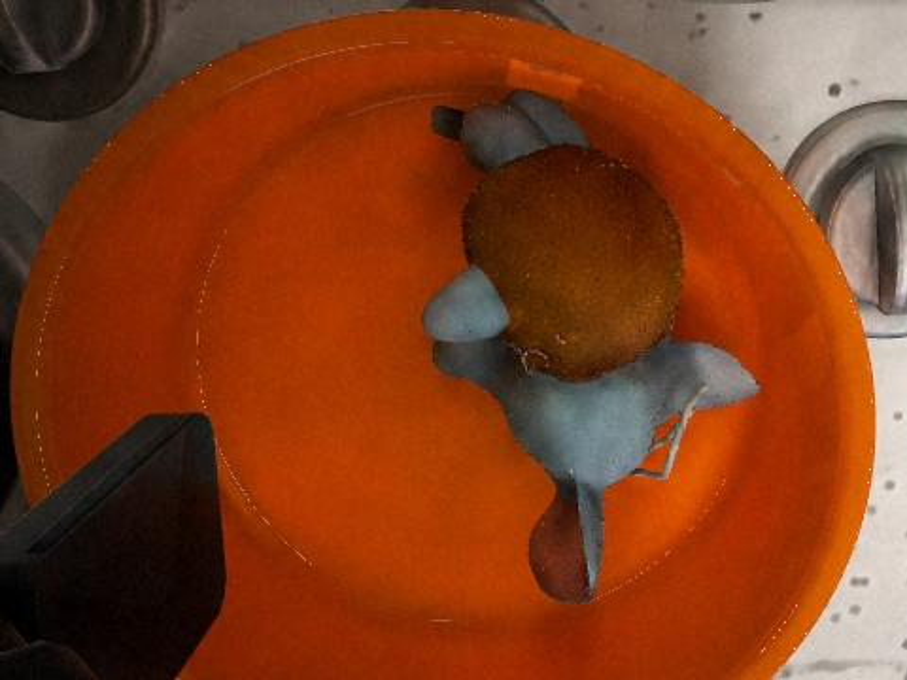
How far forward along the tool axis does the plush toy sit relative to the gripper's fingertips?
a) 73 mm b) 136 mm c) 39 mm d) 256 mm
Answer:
a)
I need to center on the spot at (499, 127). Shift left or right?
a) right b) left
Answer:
b)
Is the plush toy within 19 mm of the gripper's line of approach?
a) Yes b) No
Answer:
a)
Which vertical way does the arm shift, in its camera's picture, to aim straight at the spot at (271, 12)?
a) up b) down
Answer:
a)
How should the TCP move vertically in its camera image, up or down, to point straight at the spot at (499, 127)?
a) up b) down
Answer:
a)
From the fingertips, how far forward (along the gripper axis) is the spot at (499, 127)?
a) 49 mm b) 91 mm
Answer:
b)
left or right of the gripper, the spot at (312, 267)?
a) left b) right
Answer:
a)
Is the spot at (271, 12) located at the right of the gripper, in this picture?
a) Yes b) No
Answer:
b)
